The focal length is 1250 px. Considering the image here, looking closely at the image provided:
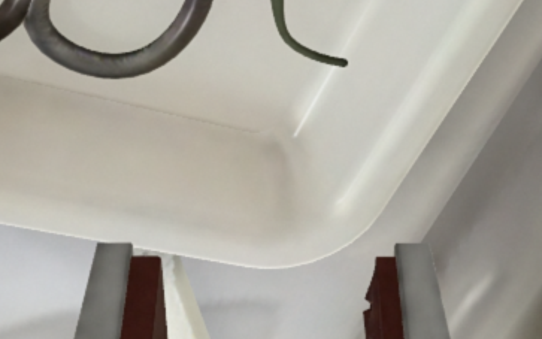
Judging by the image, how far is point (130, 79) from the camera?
169mm

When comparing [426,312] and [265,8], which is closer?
[426,312]

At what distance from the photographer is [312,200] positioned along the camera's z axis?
7.05 inches

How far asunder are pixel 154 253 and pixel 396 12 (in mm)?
53

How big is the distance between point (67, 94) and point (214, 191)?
0.081ft

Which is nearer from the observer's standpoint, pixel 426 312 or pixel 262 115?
pixel 426 312

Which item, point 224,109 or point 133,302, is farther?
point 224,109

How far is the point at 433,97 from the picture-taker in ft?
0.545

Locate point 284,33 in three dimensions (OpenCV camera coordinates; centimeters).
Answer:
(0.2, -1.8, 16.5)

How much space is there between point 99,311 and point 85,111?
57 millimetres

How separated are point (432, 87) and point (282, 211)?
30mm

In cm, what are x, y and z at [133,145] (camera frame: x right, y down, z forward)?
(-1.9, -0.3, 17.3)

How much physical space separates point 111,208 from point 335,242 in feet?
0.111

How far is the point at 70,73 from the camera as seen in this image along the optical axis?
0.167 metres

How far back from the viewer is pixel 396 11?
0.542 feet

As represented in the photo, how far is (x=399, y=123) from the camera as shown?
0.552 feet

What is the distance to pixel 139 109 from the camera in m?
0.173

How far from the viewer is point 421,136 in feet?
0.560

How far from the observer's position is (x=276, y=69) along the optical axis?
0.173 m

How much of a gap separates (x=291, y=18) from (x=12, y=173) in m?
0.042

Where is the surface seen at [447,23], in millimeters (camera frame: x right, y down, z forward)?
(22, -19, 160)
